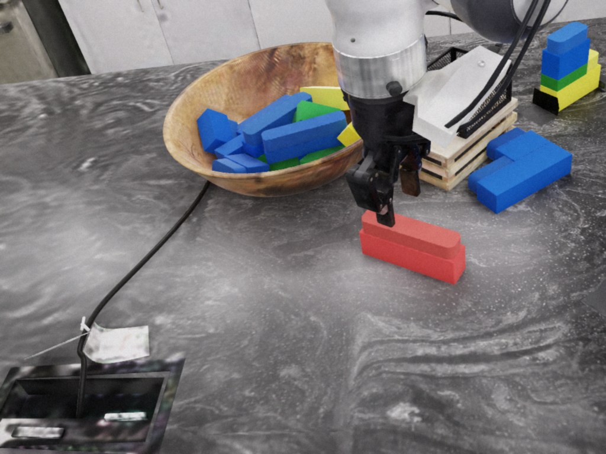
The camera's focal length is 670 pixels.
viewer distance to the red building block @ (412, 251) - 0.803 metres
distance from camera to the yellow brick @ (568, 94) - 1.000 metres
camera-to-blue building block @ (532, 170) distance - 0.875 metres
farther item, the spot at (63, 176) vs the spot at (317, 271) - the spot at (63, 176)
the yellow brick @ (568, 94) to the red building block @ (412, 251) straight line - 0.398 metres
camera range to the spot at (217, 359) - 0.781 metres
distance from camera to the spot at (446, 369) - 0.717 metres
